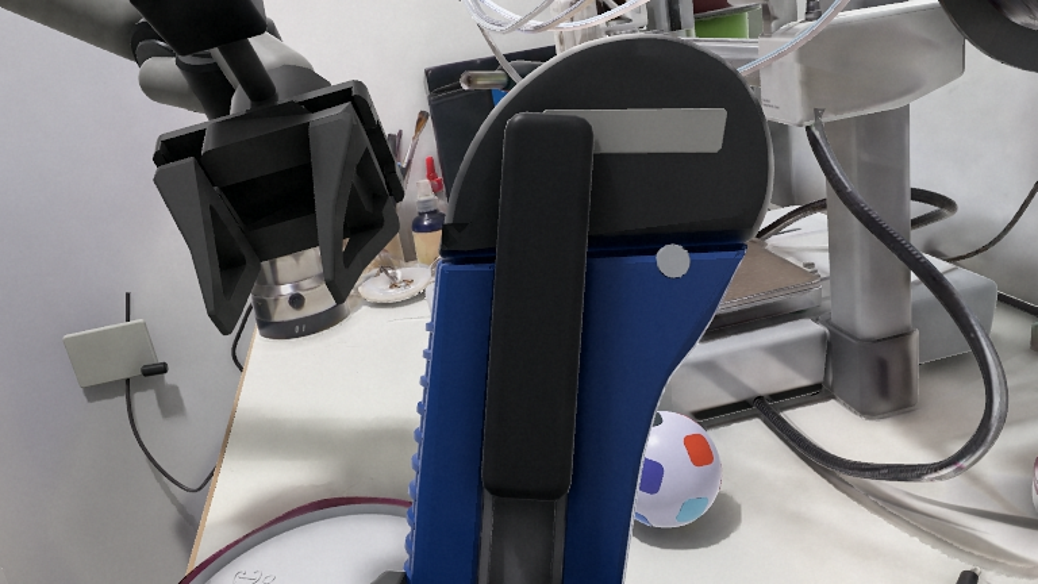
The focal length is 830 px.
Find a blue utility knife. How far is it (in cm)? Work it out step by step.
Position in the image: (566, 295)
Endpoints: (436, 269), (681, 363)
Size in pixels = sqrt((681 - 436)^2 + (363 - 269)^2) = 262 px
Physical size: about 3.3 cm
Depth = focal length * physical size / size in pixels = 830 * 3.3 / 262 = 10.5 cm
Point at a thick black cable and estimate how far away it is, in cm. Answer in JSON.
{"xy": [919, 264], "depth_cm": 40.1}
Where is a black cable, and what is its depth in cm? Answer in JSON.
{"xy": [942, 206], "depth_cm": 66.1}
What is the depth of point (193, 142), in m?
0.381
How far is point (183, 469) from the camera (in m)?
1.151
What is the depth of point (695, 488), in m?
0.459
